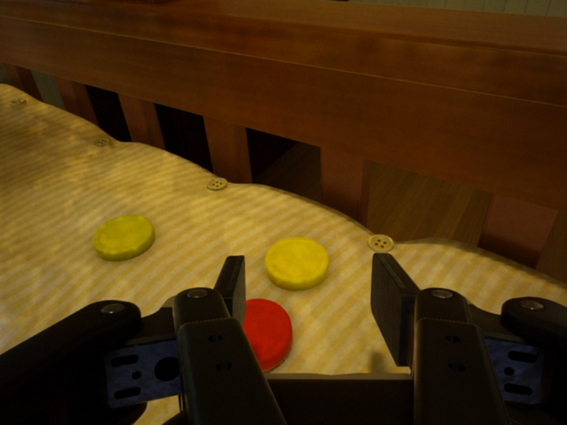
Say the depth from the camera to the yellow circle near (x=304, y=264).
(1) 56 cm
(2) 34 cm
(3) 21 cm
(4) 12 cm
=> (3) 21 cm
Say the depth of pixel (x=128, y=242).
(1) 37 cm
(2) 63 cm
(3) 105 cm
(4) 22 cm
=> (4) 22 cm
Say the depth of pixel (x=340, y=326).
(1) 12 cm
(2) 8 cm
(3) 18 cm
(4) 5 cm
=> (3) 18 cm
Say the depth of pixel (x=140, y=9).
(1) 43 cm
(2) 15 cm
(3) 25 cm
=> (3) 25 cm
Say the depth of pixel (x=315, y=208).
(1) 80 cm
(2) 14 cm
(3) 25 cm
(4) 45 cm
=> (3) 25 cm
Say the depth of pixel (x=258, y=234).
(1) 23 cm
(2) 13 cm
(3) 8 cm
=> (1) 23 cm
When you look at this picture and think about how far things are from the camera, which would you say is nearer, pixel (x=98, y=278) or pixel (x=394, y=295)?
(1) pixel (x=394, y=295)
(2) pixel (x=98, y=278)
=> (1) pixel (x=394, y=295)
